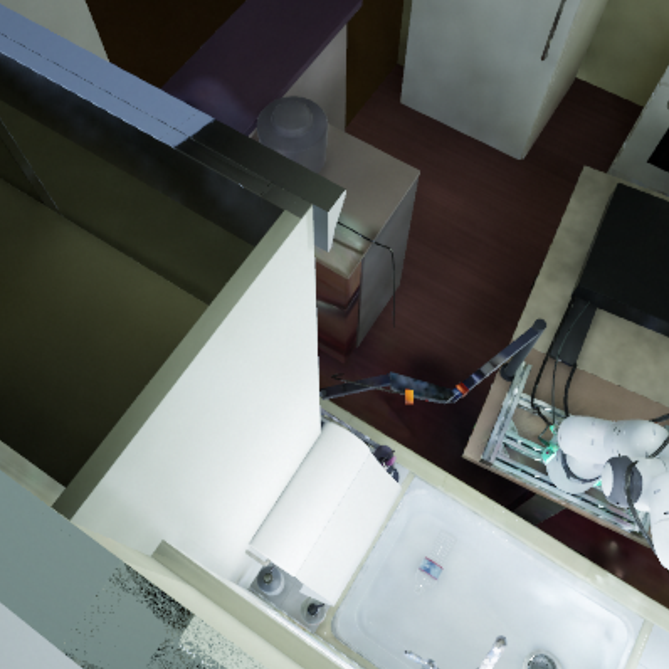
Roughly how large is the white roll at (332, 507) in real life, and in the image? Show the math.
True span ≈ 27.1 cm
Opposite edges: (290, 574), (369, 449)
Span in the image = sqrt((369 - 290)^2 + (574 - 449)^2) = 148 px
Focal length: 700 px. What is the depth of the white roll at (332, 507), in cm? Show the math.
Distance from the camera = focal length * true span / span in the image = 700 * 27.1 / 148 = 128.2 cm
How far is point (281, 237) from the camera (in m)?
0.62
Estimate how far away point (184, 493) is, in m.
0.74
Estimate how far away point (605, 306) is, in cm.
231.2
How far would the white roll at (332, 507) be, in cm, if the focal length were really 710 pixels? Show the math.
Distance from the camera = focal length * true span / span in the image = 710 * 27.1 / 148 = 130.0 cm
